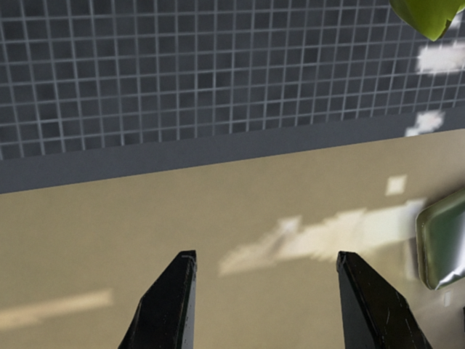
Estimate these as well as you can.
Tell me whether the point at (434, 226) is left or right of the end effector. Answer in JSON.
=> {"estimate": "right"}
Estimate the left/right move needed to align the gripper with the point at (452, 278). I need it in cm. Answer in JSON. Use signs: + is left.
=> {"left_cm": -15.7}
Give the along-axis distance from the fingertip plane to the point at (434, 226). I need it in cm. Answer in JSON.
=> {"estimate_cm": 17.5}
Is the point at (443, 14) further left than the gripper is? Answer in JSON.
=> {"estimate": false}
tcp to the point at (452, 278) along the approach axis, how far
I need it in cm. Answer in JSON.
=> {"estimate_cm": 17.1}
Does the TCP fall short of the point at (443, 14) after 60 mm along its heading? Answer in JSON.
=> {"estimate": true}
